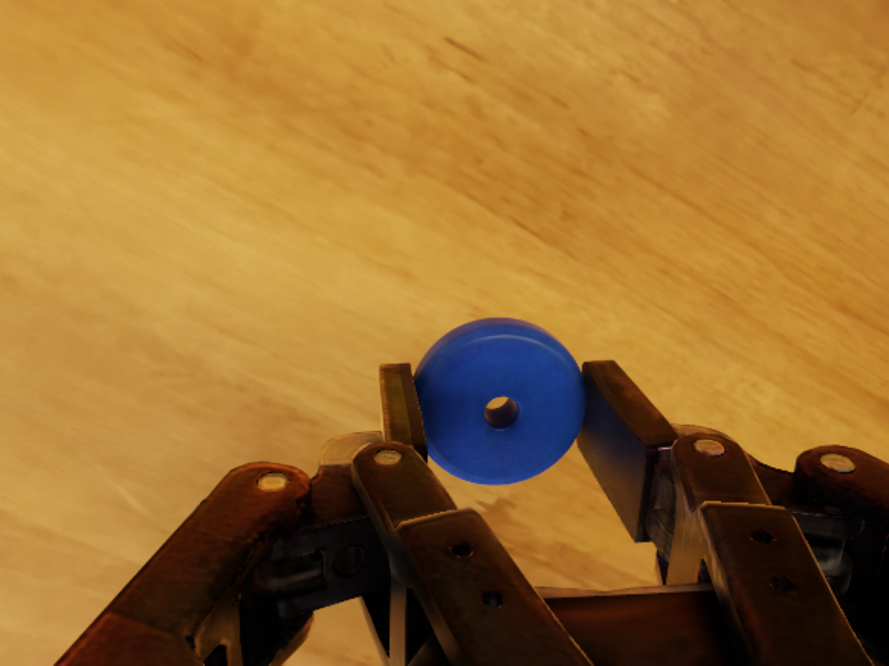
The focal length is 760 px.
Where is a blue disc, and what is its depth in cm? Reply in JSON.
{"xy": [488, 362], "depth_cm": 15.8}
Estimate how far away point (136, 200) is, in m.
0.21
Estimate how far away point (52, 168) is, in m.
0.21
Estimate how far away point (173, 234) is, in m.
0.21
